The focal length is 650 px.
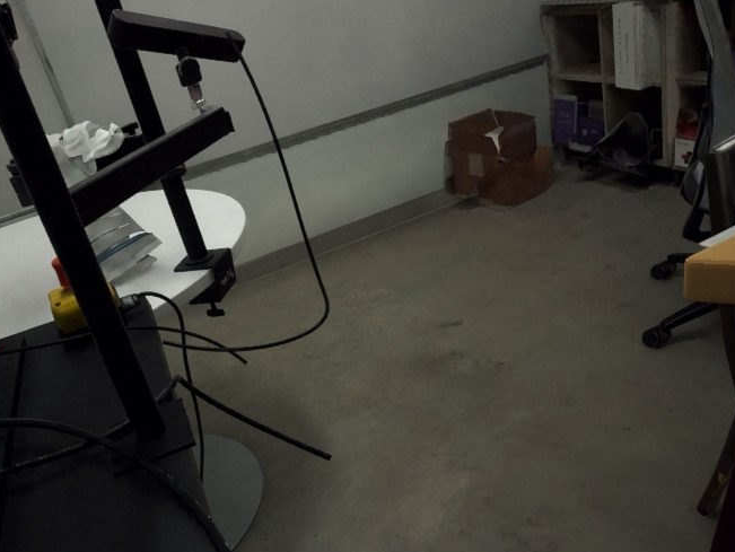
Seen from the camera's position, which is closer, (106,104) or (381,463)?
(381,463)

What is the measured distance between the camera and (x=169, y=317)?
2.67 metres

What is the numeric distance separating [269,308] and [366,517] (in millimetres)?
1198

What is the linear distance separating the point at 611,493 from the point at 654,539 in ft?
0.45

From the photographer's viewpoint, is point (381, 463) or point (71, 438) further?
point (381, 463)

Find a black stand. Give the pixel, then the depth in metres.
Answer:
(191,263), 1.163 metres

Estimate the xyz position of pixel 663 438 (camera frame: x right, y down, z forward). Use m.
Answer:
(0.698, 0.384, 1.523)

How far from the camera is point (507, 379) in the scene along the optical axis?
184.1 cm

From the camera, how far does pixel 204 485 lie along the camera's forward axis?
1685mm

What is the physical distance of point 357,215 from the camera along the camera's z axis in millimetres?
2930

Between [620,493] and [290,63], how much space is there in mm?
1954

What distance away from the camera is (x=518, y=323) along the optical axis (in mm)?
2086

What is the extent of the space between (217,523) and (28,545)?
1.11 m

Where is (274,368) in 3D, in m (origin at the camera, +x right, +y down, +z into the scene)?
(-0.308, 0.308, 2.152)

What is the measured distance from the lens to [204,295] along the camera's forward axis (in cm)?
120.4

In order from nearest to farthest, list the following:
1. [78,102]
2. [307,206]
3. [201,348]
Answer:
1. [201,348]
2. [78,102]
3. [307,206]

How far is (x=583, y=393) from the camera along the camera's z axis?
1.72m

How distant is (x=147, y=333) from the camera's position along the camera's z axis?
808mm
